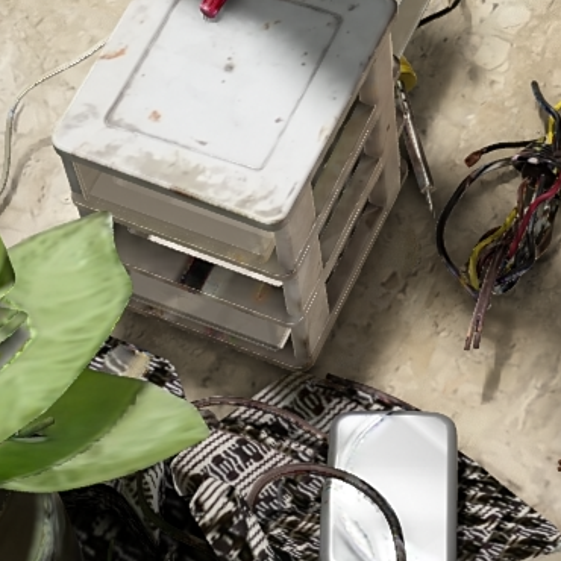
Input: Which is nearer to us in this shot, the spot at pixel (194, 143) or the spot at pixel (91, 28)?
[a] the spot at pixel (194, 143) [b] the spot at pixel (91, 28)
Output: a
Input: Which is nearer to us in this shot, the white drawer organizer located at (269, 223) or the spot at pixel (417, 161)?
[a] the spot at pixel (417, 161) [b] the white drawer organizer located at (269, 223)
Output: b
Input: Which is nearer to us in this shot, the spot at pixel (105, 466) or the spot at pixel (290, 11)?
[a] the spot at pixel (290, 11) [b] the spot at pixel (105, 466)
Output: b
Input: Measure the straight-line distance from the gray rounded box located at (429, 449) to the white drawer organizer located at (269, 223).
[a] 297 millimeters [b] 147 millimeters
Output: b
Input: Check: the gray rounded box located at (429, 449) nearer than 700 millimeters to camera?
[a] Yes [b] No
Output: b
